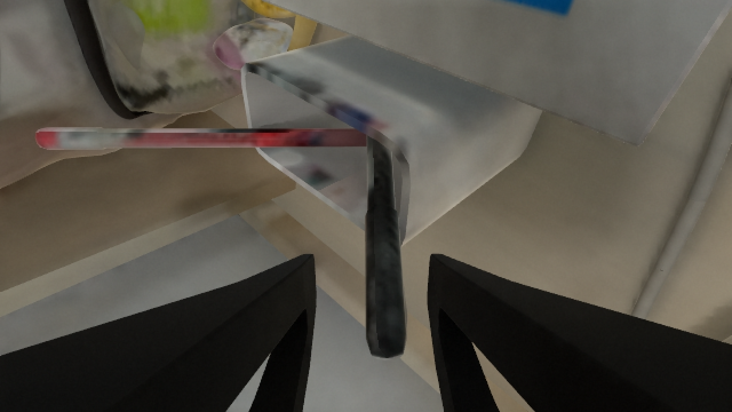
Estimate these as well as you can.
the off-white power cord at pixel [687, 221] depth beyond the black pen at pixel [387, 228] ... 4 centimeters
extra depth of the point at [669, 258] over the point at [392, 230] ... 5 centimeters
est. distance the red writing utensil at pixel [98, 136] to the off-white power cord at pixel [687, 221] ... 24 centimeters
